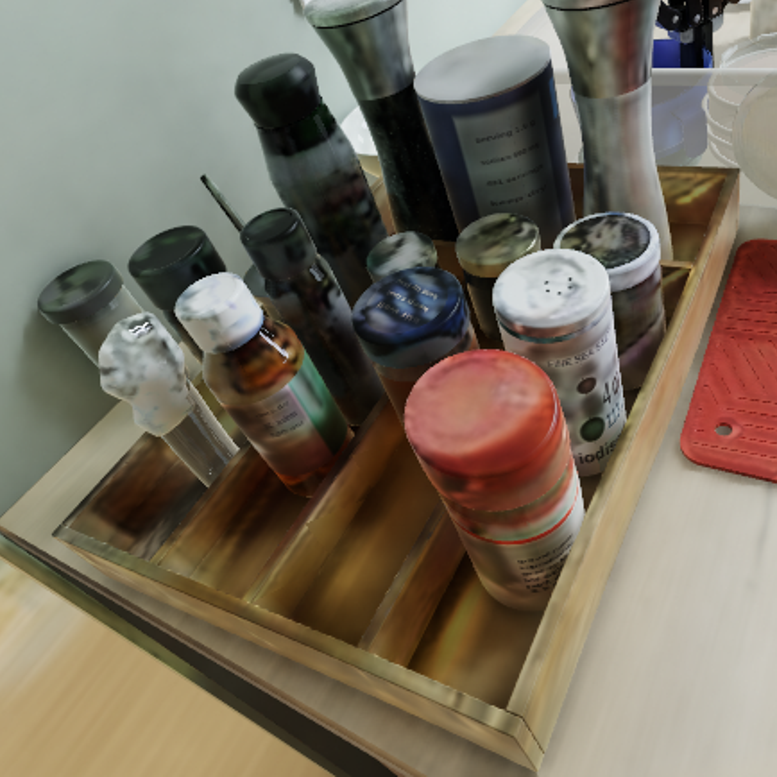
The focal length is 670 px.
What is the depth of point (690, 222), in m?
0.480
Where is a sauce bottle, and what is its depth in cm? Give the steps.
Location: (294, 430)
Edges: (225, 410), (304, 349)
Apparent span = sqrt((304 - 225)^2 + (410 - 349)^2) = 100 px
Physical span ≈ 4.6 cm
Distance from the camera = focal length * physical span / apparent span = 670 * 4.6 / 100 = 30.8 cm
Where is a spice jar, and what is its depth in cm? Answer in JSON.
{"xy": [505, 441], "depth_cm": 24.1}
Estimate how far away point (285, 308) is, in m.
0.329
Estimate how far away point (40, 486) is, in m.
0.457
